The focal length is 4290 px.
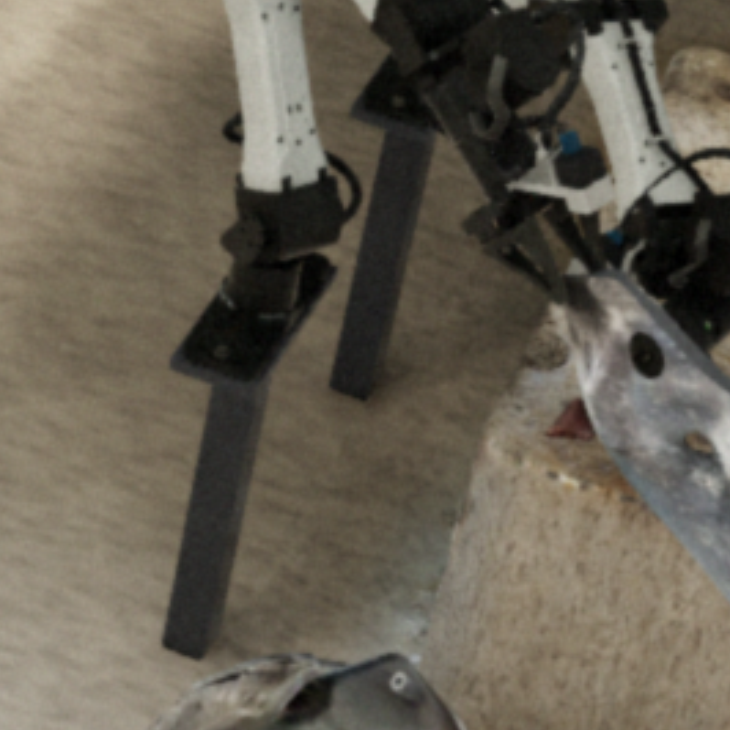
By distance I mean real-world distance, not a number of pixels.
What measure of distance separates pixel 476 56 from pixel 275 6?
0.957 ft

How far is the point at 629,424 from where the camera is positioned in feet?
11.433

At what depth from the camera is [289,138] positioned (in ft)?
12.053

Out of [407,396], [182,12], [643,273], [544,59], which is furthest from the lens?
[182,12]

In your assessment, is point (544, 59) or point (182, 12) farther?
point (182, 12)

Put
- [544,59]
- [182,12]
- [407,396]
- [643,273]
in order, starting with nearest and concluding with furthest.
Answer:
[544,59] < [643,273] < [407,396] < [182,12]

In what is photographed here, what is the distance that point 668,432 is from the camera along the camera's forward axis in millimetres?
3473

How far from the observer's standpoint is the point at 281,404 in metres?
4.347

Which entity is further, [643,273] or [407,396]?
[407,396]

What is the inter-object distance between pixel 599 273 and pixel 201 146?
1.303 m

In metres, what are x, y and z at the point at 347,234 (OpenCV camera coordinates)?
(-0.019, -0.140, 4.603)

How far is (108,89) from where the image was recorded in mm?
4741

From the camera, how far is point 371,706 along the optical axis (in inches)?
146.05

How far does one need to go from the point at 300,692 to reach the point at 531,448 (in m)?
0.291

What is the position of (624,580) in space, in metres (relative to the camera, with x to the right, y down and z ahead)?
(0.226, 0.188, 3.740)

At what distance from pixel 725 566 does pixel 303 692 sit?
0.401m

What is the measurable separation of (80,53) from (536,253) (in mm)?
1454

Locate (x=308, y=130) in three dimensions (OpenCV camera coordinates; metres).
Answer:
(-0.048, -0.202, 3.687)

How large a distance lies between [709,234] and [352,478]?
783mm

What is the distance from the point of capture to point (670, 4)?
5.096 m

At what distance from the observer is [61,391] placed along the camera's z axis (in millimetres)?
4301

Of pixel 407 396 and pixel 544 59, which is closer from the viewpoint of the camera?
pixel 544 59

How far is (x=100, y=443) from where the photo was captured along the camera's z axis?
4.246 metres
